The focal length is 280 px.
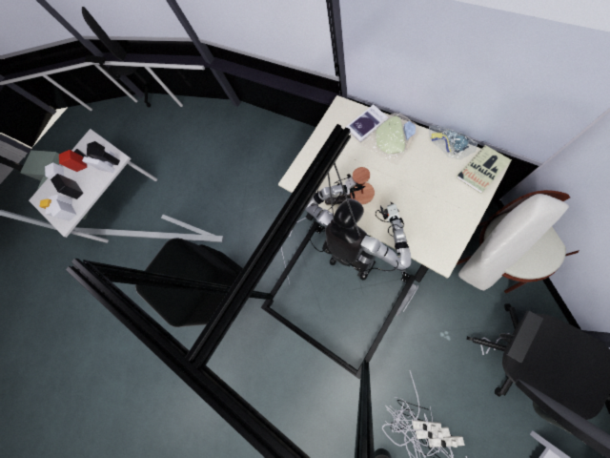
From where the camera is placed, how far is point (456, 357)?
6.809 feet

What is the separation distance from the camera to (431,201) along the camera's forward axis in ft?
5.437

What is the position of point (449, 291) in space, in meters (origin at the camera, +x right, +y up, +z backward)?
(1.149, -0.497, -2.207)

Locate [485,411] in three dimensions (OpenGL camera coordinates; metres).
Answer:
(1.269, -1.283, -1.950)

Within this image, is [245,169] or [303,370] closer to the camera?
[303,370]

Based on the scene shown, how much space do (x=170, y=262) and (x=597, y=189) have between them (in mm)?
2451

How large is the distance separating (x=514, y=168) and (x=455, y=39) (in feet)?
3.389

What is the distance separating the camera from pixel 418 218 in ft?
5.399

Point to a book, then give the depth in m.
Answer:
(358, 132), 1.857 m

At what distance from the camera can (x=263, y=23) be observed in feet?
6.188

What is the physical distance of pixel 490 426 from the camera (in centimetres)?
192.1

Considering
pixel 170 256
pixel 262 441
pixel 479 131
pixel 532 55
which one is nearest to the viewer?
pixel 262 441

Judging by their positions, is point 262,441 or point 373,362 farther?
point 373,362

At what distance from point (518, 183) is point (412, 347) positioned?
1429 mm

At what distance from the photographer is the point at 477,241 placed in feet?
7.436

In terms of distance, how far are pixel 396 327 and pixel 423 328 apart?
8.15 inches

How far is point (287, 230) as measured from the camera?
68.4 cm

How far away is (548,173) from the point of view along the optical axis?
5.353 feet

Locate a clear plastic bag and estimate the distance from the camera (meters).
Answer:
[467, 146], 1.649 meters
